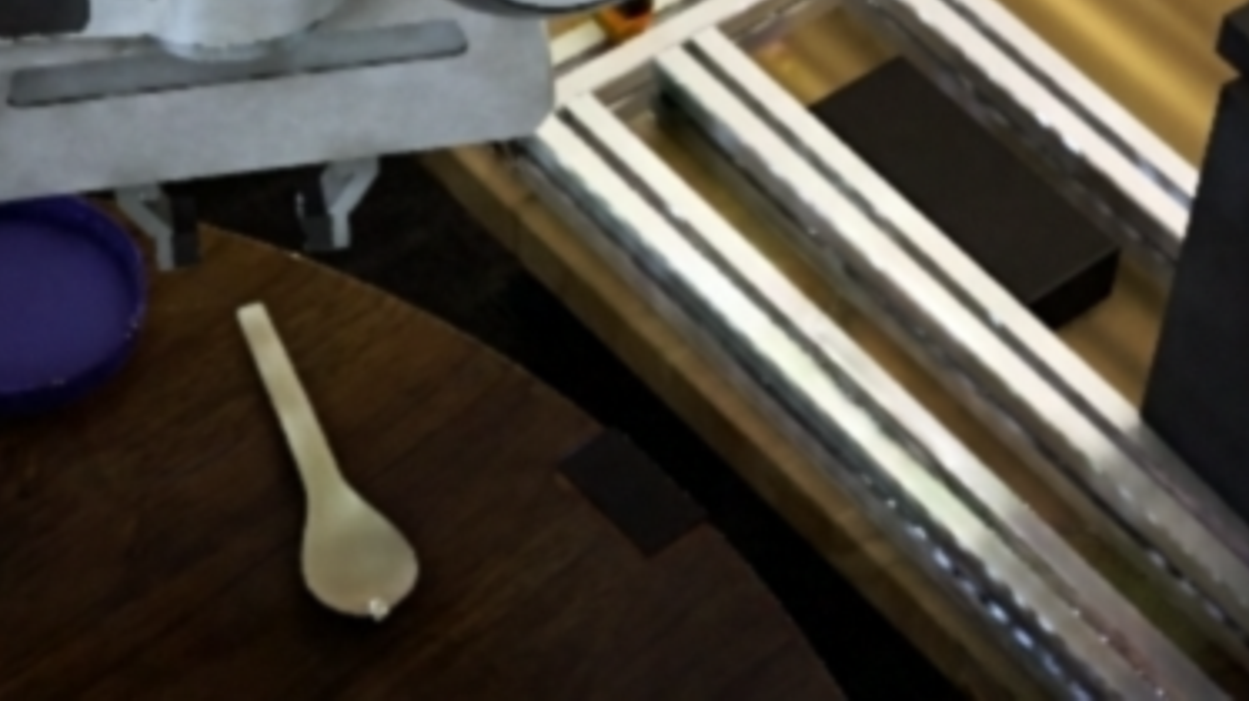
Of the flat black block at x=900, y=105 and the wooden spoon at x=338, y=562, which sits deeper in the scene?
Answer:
The flat black block
